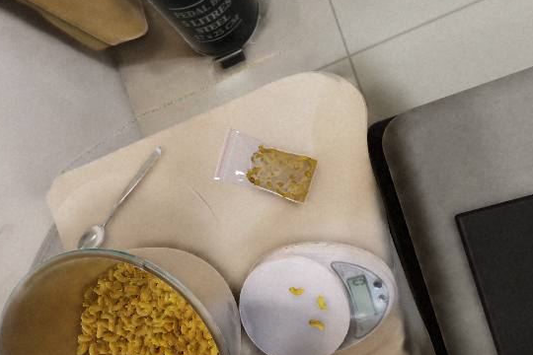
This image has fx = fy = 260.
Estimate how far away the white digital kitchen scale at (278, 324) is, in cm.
26.0
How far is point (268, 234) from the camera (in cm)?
28.3
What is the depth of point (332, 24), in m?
0.48
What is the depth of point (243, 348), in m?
0.30
